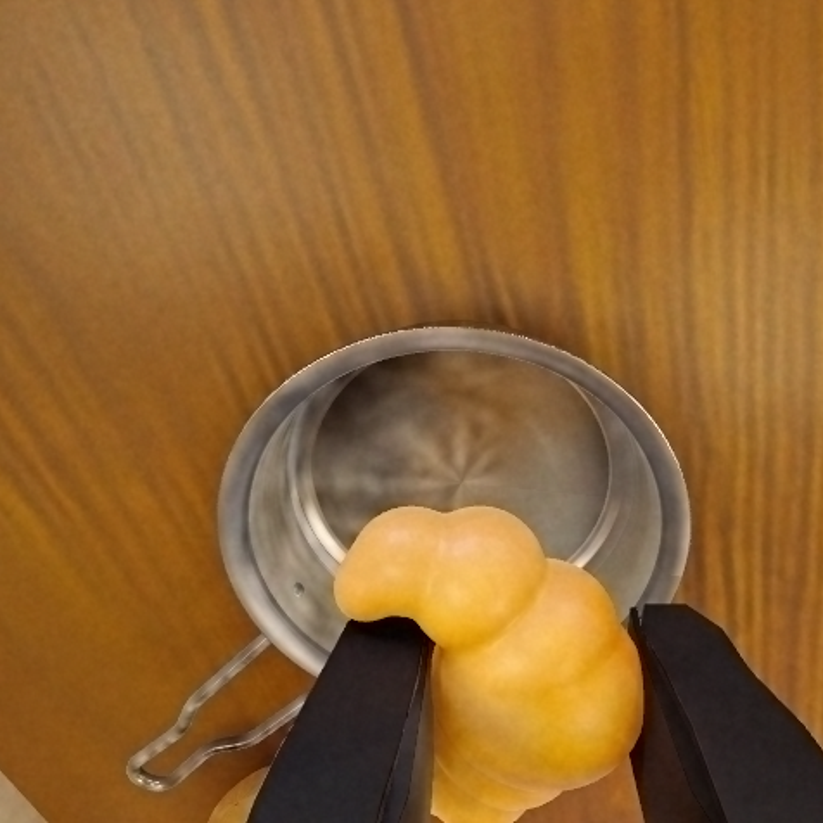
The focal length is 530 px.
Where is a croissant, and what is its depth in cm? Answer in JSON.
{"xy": [555, 631], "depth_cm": 7.1}
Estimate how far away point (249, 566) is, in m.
0.116
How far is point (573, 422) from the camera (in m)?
0.134
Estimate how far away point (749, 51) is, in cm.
10.4
